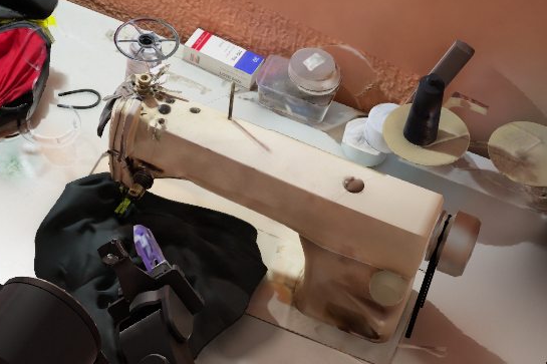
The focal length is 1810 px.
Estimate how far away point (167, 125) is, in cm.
228.4
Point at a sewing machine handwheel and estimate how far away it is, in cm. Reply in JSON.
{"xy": [465, 229], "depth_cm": 223.0}
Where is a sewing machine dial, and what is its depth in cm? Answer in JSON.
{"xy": [389, 288], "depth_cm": 226.0}
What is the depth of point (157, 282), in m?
2.16
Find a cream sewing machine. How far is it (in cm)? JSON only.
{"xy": [307, 193], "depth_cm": 224.8}
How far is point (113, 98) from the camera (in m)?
2.33
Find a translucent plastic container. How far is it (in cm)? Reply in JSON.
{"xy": [310, 65], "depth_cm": 253.1}
